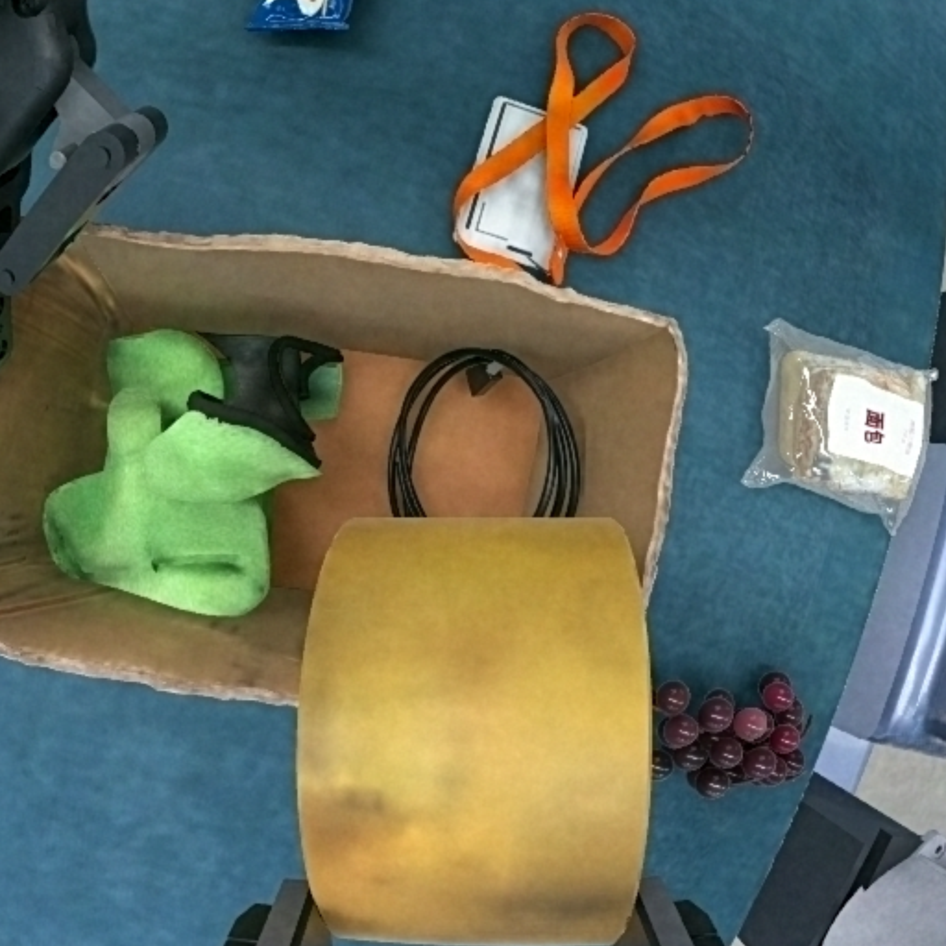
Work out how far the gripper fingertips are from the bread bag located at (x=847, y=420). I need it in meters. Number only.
0.341
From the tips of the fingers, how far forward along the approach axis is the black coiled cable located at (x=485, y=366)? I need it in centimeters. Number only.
21.2
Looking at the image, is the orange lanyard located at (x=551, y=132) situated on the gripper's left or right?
right
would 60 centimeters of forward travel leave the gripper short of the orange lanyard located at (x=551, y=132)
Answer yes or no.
No
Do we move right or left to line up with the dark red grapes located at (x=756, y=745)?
right
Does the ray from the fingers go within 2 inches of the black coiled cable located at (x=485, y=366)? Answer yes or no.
No
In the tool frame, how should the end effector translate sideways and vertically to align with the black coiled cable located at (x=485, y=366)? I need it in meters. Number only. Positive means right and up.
[0.010, 0.123]
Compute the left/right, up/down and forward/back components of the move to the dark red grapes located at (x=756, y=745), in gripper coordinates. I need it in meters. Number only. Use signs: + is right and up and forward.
[0.172, -0.080, 0.254]
